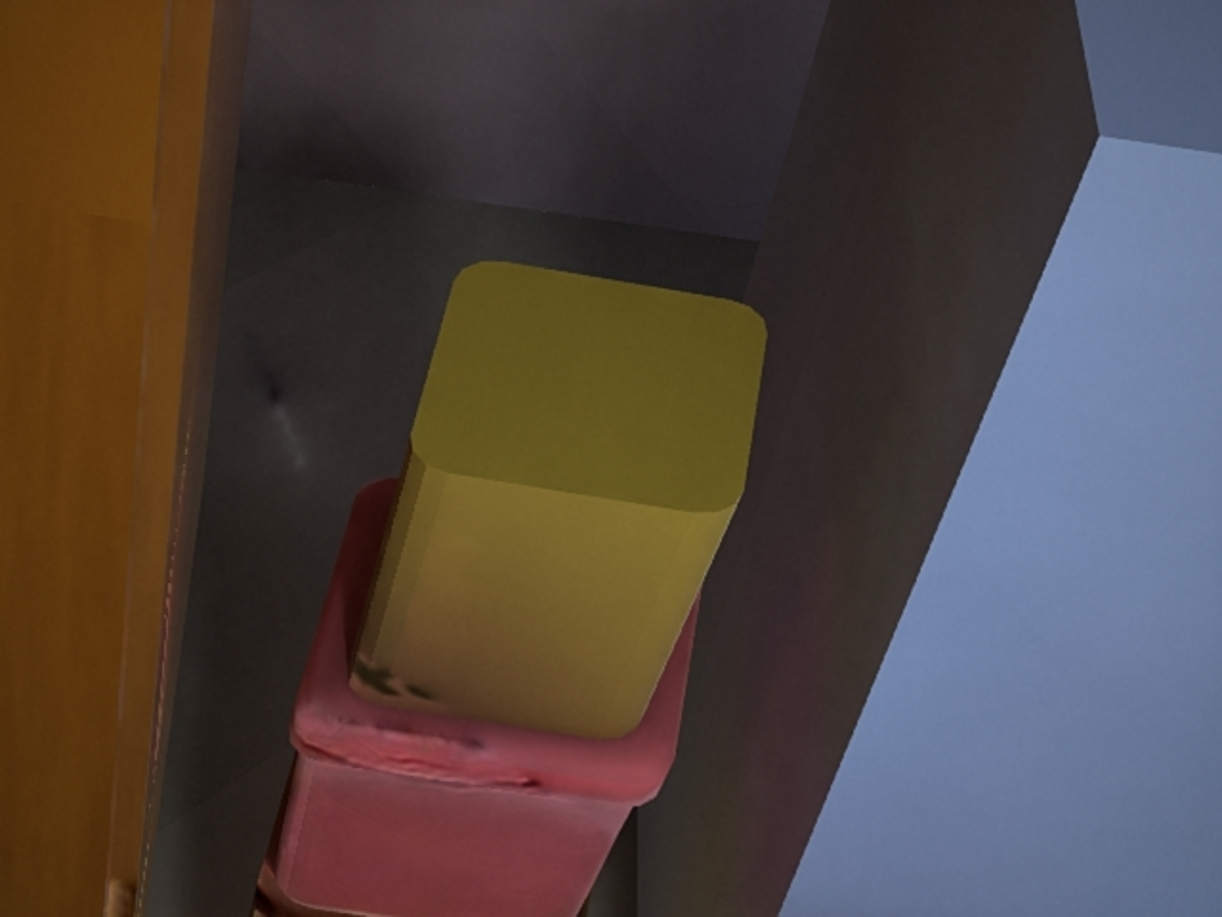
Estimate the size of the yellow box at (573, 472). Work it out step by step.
Actual size ~ 23.2 cm
Edge pixels: (506, 723), (625, 283)
Size in the image = sqrt((625 - 506)**2 + (723 - 283)**2) = 456 px
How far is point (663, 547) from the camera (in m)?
1.17
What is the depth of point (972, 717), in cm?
124.0
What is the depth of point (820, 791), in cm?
131.0
